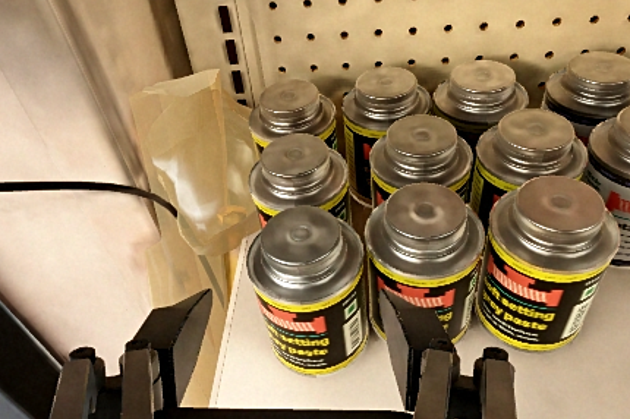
<question>Quick question, how long is the dark label can at 535,279?</question>
<answer>4.3 inches.</answer>
<question>What's the depth of the dark label can at 535,279 in this frame?</question>
<answer>10.9 inches.</answer>
